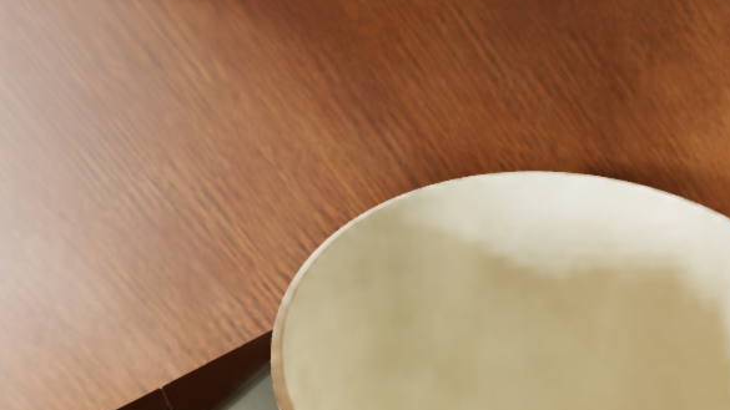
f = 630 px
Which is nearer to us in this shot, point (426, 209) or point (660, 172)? Point (426, 209)
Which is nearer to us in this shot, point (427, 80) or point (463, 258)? Point (463, 258)
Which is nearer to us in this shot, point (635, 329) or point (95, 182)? Point (635, 329)
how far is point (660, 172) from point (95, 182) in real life 130 millimetres
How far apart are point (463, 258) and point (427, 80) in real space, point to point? 47 millimetres
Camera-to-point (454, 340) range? 125 millimetres
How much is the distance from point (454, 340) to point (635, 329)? 36 millimetres
